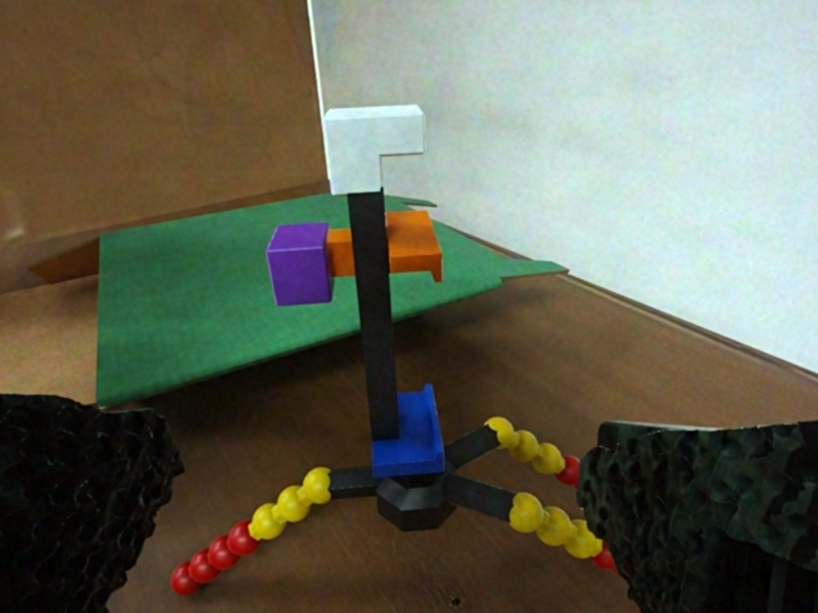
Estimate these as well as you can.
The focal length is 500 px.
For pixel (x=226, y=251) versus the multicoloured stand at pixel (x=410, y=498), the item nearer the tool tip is the multicoloured stand.
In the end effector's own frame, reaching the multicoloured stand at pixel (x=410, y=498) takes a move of 0.5 centimeters right, 5.6 centimeters down and 8.5 centimeters forward.
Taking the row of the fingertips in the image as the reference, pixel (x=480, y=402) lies above it.
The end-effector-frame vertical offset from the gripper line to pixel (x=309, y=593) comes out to 11.2 centimeters down.
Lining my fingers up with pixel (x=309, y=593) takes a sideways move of 3.7 centimeters left.
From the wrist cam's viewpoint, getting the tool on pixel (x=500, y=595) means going down.
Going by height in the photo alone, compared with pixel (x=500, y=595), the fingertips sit higher.
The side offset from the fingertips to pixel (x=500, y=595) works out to 4.3 centimeters right.
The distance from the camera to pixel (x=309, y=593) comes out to 21.1 centimeters.
